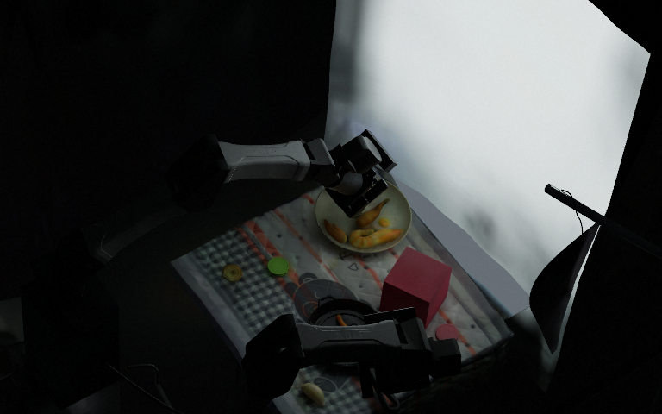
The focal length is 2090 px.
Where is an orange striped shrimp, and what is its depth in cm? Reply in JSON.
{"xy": [367, 243], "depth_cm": 417.7}
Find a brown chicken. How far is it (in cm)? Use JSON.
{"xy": [366, 219], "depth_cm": 420.8}
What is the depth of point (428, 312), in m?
4.040
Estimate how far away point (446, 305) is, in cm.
412.6
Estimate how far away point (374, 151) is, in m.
4.048
